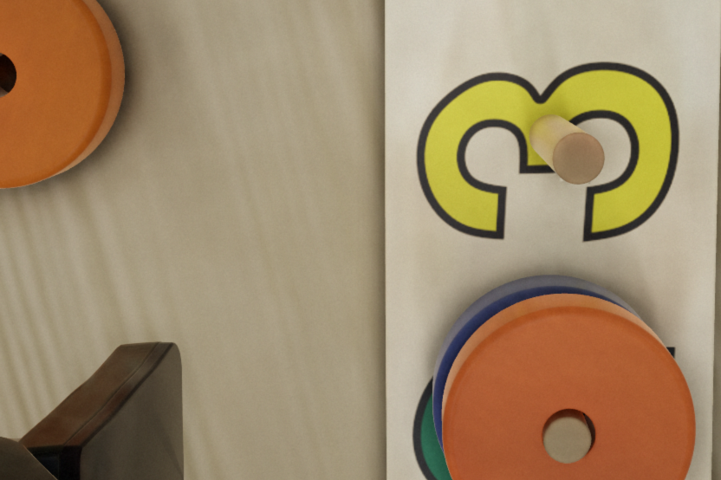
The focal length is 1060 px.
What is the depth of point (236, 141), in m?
0.181
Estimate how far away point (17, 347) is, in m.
0.183
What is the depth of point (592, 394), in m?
0.150
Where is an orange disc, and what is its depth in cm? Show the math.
Location: (634, 372)
Endpoints: (441, 421), (695, 421)
Size in pixels = 695 - 441 = 254 px
Real size ≈ 3.6 cm
Distance from the camera = focal length × real size / size in pixels = 1060 × 3.6 / 254 = 15.0 cm
